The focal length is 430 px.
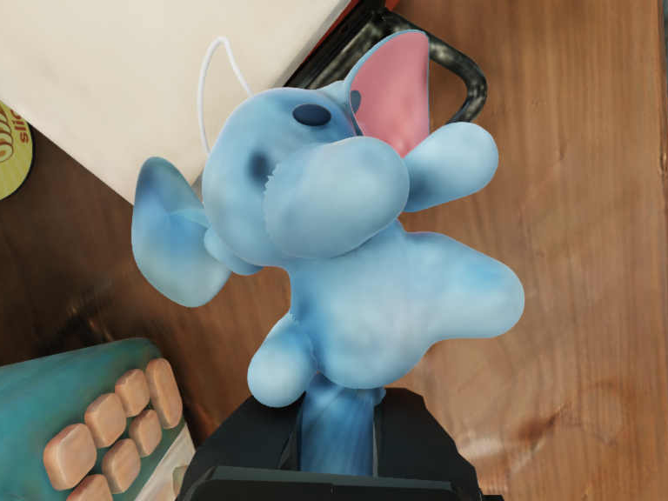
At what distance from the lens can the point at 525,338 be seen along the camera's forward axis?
236 millimetres

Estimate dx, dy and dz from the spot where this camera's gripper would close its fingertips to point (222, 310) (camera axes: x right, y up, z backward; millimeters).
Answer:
(-63, 13, -129)

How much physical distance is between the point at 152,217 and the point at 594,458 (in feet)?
0.91

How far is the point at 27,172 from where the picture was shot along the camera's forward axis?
0.23 metres

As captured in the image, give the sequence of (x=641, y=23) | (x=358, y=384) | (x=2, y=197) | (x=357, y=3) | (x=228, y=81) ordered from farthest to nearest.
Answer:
(x=2, y=197) → (x=641, y=23) → (x=357, y=3) → (x=228, y=81) → (x=358, y=384)

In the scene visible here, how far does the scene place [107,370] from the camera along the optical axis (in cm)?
18.8

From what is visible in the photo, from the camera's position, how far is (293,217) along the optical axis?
0.237 ft

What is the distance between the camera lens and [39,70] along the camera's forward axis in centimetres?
12.1

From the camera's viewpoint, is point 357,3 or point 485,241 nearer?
point 357,3

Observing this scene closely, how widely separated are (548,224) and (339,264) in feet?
0.59

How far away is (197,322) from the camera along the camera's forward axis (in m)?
0.24

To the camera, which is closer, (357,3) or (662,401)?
(357,3)

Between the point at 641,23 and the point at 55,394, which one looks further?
the point at 641,23

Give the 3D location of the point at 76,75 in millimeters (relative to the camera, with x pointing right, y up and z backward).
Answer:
(-70, 48, -121)

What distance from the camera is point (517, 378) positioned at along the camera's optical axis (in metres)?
0.24

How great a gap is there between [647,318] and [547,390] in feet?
0.22

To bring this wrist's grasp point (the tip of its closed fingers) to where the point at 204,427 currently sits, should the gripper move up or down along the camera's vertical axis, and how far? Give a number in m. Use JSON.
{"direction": "down", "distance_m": 0.057}

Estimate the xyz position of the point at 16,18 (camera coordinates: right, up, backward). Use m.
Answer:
(-0.085, 0.062, -0.119)

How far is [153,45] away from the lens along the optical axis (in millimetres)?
119

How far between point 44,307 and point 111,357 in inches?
3.02

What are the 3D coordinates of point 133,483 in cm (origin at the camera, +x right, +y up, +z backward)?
(-8.6, -10.0, -18.9)

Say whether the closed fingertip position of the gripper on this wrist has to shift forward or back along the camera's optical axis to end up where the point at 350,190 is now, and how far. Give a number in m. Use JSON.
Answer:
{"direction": "back", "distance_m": 0.047}

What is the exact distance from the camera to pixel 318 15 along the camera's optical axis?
0.379 ft

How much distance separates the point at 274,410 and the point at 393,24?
14.9 cm

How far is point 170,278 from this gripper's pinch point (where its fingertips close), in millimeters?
57

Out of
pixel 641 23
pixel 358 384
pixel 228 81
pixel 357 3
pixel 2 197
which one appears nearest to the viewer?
pixel 358 384

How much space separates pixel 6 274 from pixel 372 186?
254 mm
